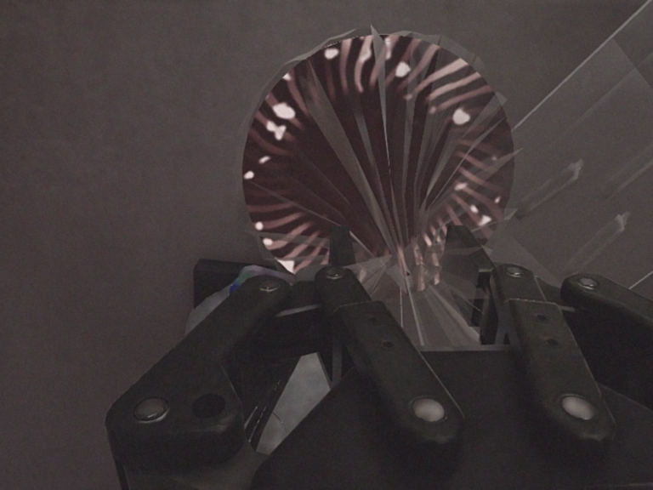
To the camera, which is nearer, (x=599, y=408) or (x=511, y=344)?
(x=599, y=408)

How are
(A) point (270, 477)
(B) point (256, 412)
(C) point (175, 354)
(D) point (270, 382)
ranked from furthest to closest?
1. (B) point (256, 412)
2. (D) point (270, 382)
3. (C) point (175, 354)
4. (A) point (270, 477)

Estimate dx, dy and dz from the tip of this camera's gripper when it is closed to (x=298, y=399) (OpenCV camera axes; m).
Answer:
(-0.051, 0.136, 0.225)

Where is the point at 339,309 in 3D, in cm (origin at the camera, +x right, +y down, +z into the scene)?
(0.3, 1.5, 10.2)

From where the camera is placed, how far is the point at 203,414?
0.273ft

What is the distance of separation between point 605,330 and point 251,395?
99 mm

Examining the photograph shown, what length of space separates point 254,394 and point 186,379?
3.2 centimetres

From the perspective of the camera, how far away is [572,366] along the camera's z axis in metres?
0.08

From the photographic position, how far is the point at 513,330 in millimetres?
98

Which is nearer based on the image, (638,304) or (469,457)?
(469,457)

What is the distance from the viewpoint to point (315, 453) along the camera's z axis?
0.07m

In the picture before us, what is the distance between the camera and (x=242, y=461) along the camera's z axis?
80 mm

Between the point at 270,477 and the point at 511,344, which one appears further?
the point at 511,344

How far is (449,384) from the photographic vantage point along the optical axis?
89 millimetres

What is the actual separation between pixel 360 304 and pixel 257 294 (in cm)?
2.9

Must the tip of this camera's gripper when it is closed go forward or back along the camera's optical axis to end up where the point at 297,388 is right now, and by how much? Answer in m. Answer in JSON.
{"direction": "forward", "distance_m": 0.224}

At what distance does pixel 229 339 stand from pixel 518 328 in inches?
2.45

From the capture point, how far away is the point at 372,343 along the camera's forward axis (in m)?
0.09

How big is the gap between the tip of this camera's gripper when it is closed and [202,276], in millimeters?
330

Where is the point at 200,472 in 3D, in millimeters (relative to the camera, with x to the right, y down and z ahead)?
(-22, 39, 78)

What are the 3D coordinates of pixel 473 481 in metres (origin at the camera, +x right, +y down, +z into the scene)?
(0.023, 0.036, 0.069)

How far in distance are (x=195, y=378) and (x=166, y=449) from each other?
0.01 m

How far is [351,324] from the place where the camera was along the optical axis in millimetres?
96

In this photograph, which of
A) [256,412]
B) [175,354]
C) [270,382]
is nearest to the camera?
[175,354]

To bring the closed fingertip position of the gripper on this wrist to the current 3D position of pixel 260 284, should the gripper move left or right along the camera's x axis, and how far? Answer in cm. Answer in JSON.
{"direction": "left", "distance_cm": 4.4}

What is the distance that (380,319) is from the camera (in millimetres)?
98
